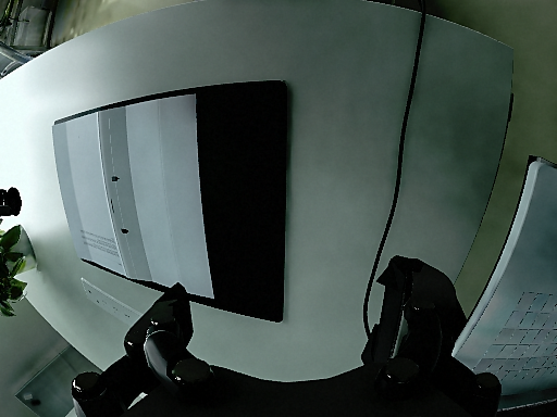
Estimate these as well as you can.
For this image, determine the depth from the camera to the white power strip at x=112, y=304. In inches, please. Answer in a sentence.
From the lens, the white power strip at x=112, y=304 is about 19.2 inches away.
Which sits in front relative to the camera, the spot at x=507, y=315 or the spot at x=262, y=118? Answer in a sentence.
In this photo, of the spot at x=507, y=315 and the spot at x=262, y=118, the one closer to the camera is the spot at x=507, y=315.
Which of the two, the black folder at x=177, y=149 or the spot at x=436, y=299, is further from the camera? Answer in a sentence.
Given the black folder at x=177, y=149 and the spot at x=436, y=299, the farther one from the lens is the black folder at x=177, y=149.
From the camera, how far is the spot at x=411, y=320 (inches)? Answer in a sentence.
The spot at x=411, y=320 appears at a camera distance of 2.5 inches.
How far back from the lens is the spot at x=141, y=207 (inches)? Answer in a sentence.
Relative to the camera, the spot at x=141, y=207 sits at a depth of 13.9 inches.
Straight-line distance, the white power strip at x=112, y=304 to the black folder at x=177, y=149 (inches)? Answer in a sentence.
Taking depth into account, the white power strip at x=112, y=304 and the black folder at x=177, y=149 are 17.4 inches apart.
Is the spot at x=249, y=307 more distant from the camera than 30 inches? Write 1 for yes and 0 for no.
0
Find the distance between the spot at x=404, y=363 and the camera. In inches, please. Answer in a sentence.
Looking through the camera, the spot at x=404, y=363 is about 1.7 inches away.
